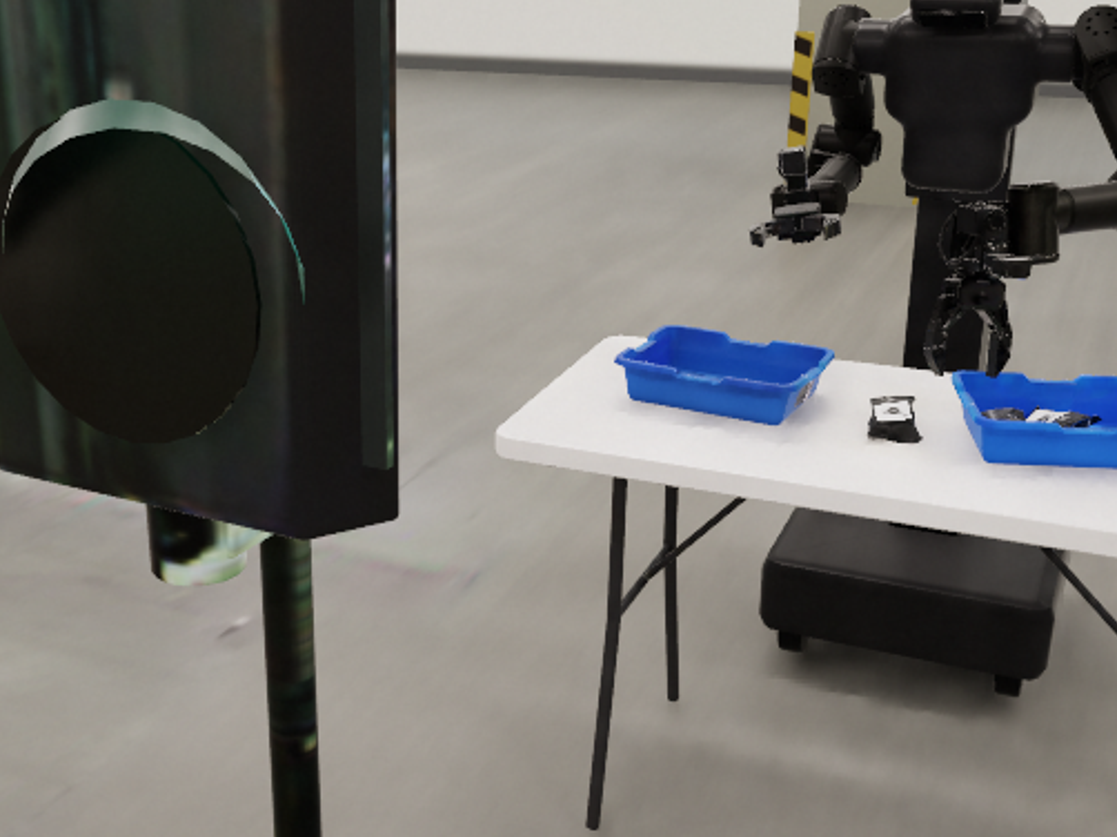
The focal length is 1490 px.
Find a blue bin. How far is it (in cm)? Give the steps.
Pixel: (657, 375)
Opposite edges: (614, 358), (816, 389)
Apparent size = sqrt((816 - 614)^2 + (389 - 358)^2) = 204 px
True size: about 34.4 cm
Distance from the camera = focal length * true size / apparent size = 1490 * 34.4 / 204 = 251.3 cm
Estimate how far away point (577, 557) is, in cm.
371.0
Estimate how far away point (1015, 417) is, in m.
2.32
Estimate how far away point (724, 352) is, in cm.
265.0
